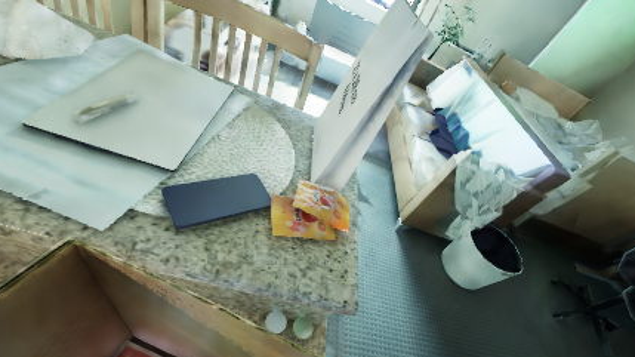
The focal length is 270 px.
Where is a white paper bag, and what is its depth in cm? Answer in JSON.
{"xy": [333, 169], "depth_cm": 50.3}
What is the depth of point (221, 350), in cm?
28.2
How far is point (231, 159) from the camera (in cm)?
47.8
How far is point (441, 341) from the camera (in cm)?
155.4
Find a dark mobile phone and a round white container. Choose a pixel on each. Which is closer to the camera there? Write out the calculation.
Dark mobile phone: pixel (185, 197), depth ≈ 38.5 cm
Round white container: pixel (489, 264), depth ≈ 162.5 cm
Compare the depths: 38.5 < 162.5
Closer to the camera: dark mobile phone
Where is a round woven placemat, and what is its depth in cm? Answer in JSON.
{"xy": [253, 131], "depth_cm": 55.1}
